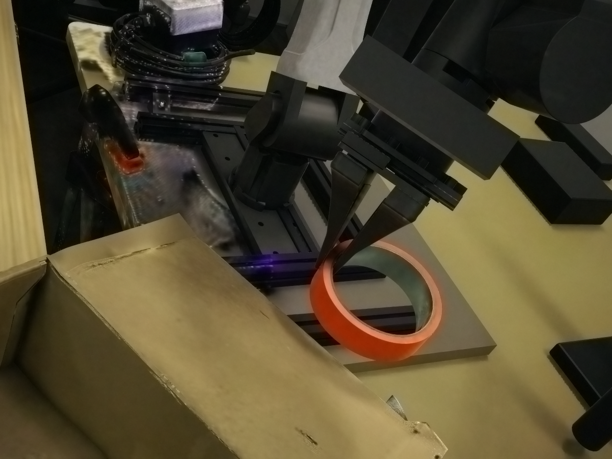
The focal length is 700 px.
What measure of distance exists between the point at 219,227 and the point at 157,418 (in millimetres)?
305

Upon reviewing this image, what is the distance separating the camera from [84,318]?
16.42 inches

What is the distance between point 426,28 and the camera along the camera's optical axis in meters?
1.017

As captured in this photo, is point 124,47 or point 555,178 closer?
point 124,47

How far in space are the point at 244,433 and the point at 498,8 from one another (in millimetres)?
271

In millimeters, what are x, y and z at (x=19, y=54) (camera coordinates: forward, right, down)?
(2182, -889, -544)

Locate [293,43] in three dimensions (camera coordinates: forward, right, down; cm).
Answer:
(63.3, -1.1, -16.7)

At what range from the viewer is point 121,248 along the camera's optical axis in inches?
18.48

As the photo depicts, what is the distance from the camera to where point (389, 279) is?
73.2 cm

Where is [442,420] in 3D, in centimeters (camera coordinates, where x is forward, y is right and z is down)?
(63.8, 12.4, 17.4)

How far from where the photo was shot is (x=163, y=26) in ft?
2.745

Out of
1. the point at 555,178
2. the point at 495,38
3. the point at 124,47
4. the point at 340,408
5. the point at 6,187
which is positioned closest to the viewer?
the point at 495,38

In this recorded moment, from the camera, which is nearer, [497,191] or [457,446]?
[457,446]

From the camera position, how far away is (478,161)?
342mm

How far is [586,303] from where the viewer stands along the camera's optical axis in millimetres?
888

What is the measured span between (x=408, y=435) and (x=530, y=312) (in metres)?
0.409

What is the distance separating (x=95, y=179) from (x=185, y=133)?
0.350 feet

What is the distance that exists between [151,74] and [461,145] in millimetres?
586

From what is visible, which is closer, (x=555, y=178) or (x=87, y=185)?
(x=87, y=185)

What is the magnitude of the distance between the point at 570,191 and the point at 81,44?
0.681 metres

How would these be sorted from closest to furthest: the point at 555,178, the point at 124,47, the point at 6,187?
1. the point at 6,187
2. the point at 124,47
3. the point at 555,178

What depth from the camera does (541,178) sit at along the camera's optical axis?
1.015 m

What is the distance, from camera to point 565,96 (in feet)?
1.166
